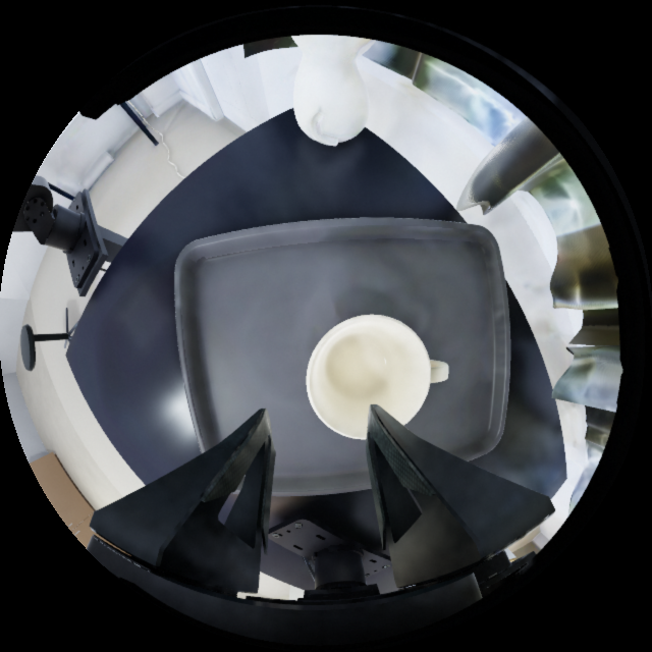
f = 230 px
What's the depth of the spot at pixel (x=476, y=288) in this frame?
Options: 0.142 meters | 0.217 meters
0.217 meters
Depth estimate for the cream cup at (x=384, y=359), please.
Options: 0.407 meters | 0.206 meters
0.206 meters
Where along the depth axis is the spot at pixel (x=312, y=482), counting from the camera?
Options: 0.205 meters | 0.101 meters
0.205 meters
